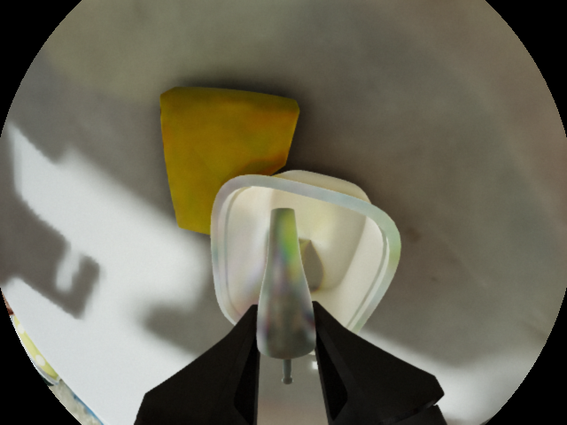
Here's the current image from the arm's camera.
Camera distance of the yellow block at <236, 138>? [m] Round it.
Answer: 0.10
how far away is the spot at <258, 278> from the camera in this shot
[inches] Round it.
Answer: 6
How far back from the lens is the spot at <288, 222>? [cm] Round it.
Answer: 9
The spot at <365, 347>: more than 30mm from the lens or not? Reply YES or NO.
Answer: YES.
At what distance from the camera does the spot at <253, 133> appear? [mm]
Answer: 97
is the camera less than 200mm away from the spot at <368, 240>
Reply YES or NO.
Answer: YES.
